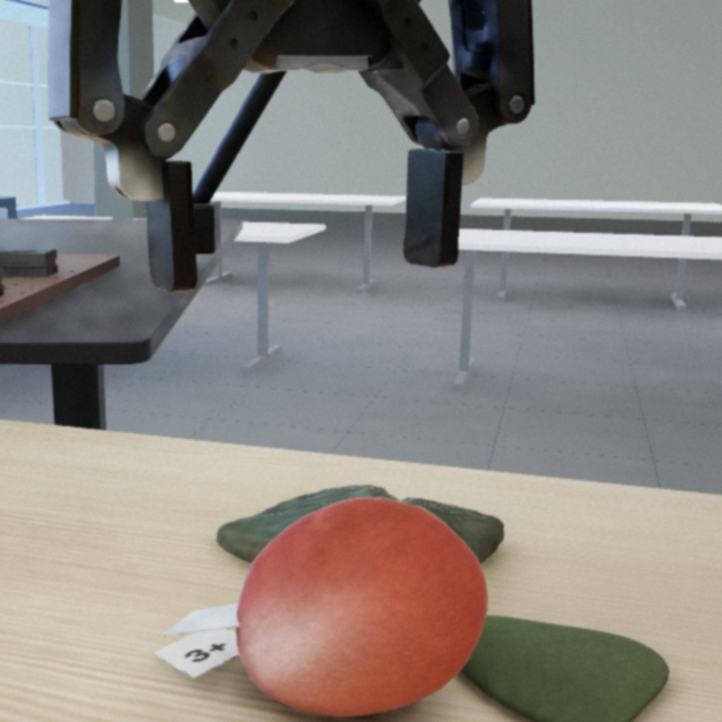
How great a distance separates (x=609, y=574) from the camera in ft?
1.401

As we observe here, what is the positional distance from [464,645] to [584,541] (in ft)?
0.583

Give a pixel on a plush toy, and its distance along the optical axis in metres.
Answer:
(311, 593), 0.291 metres

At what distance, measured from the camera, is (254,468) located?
0.543 meters

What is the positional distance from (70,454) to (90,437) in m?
0.034

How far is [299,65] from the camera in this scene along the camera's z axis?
0.912 feet

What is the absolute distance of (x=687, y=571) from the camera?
43.3 cm

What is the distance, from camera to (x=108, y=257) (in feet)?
3.848

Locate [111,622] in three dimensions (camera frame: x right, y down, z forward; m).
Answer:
(-0.095, 0.099, 0.365)

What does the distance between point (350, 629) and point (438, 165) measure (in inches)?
5.66

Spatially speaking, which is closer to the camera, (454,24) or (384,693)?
(384,693)

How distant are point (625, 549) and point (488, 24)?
0.816 ft

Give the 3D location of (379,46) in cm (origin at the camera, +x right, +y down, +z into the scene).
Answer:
(0.5, -9.1, 28.9)

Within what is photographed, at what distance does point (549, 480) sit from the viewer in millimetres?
540

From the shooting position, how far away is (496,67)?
1.022 feet

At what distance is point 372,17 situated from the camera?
0.286 meters
